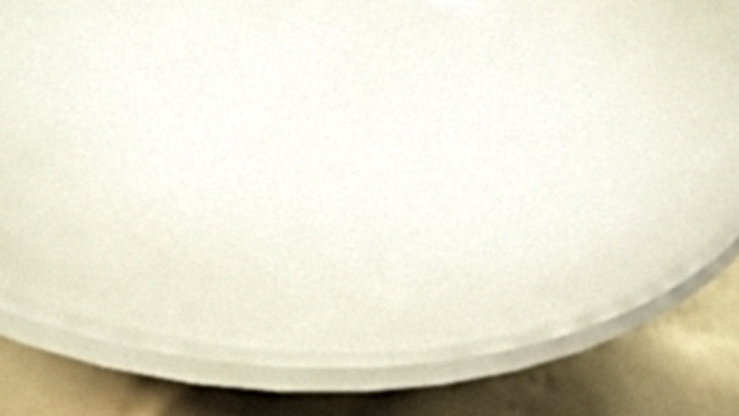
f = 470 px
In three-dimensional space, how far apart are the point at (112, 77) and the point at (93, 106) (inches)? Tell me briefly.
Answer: Straight line: 0.4 inches.
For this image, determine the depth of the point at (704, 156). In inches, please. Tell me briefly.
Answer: Close to 2.6 inches.
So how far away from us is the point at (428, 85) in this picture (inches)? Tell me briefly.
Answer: Looks like 4.5 inches.
